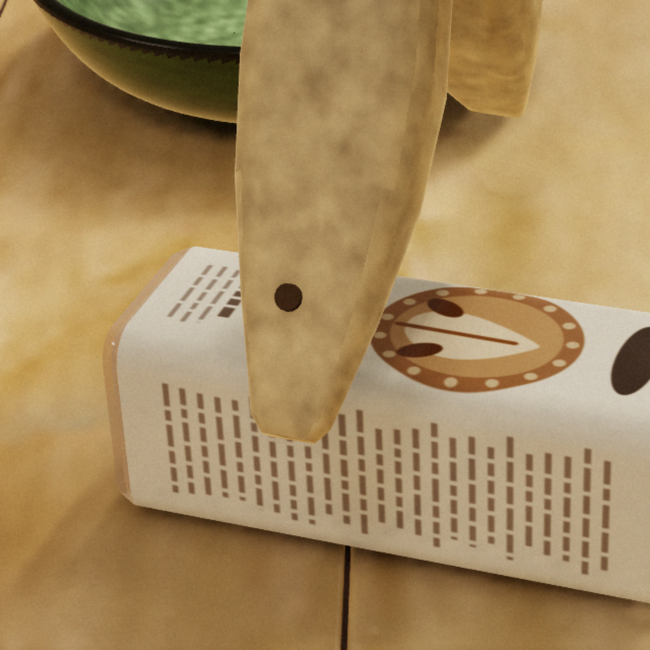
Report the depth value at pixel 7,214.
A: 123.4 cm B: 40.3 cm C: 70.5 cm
C: 70.5 cm
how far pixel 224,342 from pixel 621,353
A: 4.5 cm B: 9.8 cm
B: 9.8 cm
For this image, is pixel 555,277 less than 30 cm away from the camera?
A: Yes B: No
B: No
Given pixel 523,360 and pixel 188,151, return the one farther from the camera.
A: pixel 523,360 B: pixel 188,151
B: pixel 188,151
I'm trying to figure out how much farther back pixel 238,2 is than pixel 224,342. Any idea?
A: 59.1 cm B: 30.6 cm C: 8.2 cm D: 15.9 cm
B: 30.6 cm
